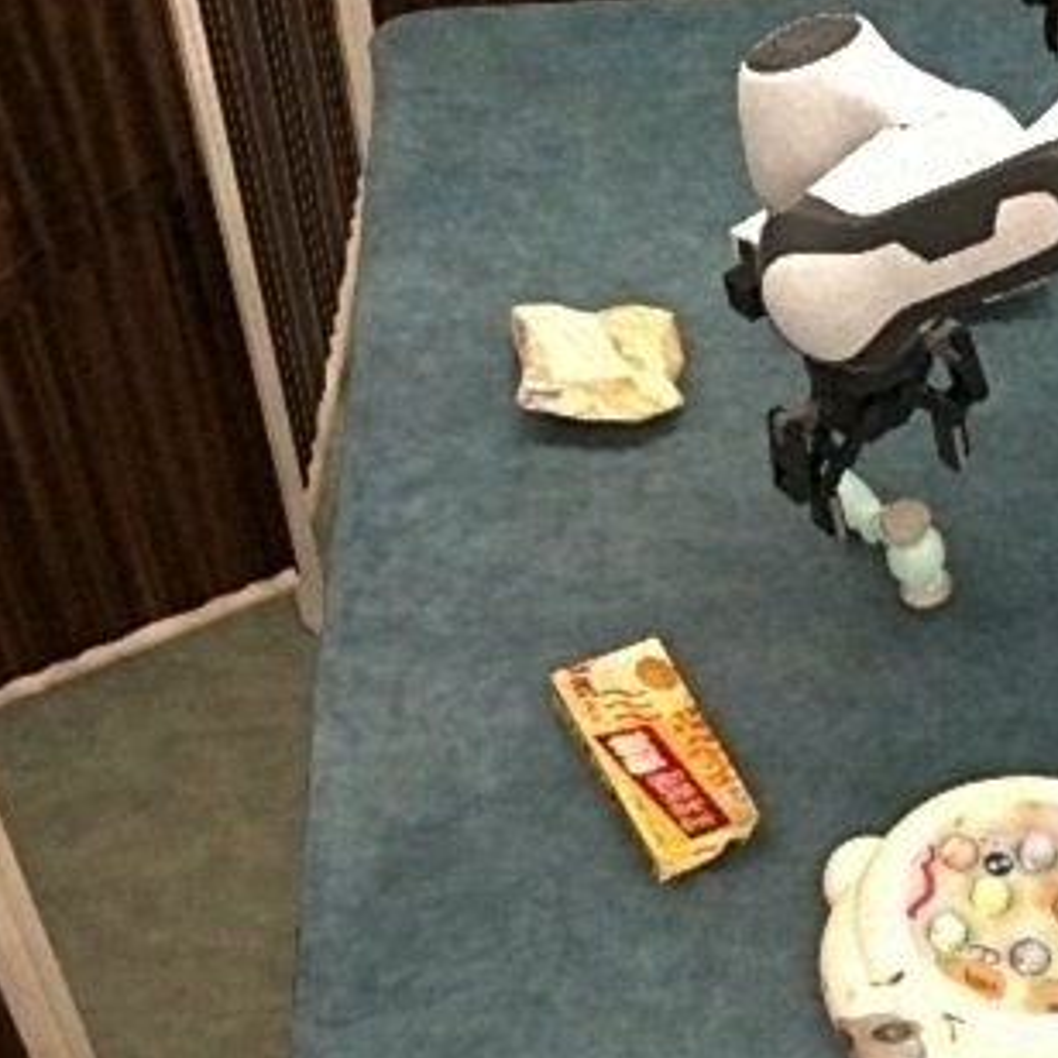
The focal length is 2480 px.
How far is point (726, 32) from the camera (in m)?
2.049
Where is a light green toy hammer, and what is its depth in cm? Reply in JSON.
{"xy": [918, 585], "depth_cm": 159.9}
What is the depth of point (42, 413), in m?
2.159
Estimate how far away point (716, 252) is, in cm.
185.9
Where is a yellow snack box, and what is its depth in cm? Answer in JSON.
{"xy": [668, 815], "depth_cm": 147.2}
